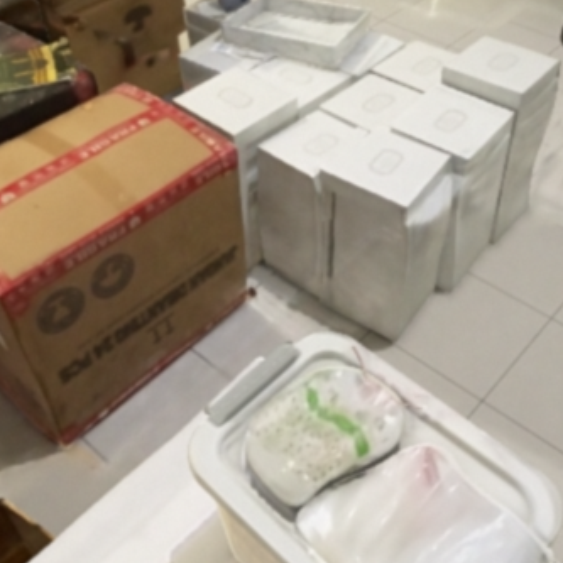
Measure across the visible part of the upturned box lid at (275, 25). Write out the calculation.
Real size ≈ 35.2 cm
Edge pixels: (224, 18), (359, 39)
Size in pixels = sqrt((359 - 224)^2 + (39 - 18)^2) = 137 px
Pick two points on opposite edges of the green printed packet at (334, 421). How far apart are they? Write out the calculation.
Real size ≈ 11.9 cm
Edge pixels: (254, 475), (387, 386)
Size in pixels = sqrt((387 - 254)^2 + (475 - 386)^2) = 160 px
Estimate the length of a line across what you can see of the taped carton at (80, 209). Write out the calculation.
Real size ≈ 56.5 cm
Edge pixels: (39, 126), (158, 365)
Size in pixels = sqrt((158 - 39)^2 + (365 - 126)^2) = 267 px
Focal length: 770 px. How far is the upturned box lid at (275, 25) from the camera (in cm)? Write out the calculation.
Distance = focal length * real size / size in pixels = 770 * 35.2 / 137 = 197.8 cm
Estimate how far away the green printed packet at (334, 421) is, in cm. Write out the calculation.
Distance = focal length * real size / size in pixels = 770 * 11.9 / 160 = 57.3 cm
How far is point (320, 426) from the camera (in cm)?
55.2
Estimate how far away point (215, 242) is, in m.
1.642
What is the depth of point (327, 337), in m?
0.629
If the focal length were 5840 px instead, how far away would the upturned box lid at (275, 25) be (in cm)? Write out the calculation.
Distance = focal length * real size / size in pixels = 5840 * 35.2 / 137 = 1500.5 cm
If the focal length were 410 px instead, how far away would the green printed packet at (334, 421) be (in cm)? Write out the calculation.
Distance = focal length * real size / size in pixels = 410 * 11.9 / 160 = 30.5 cm
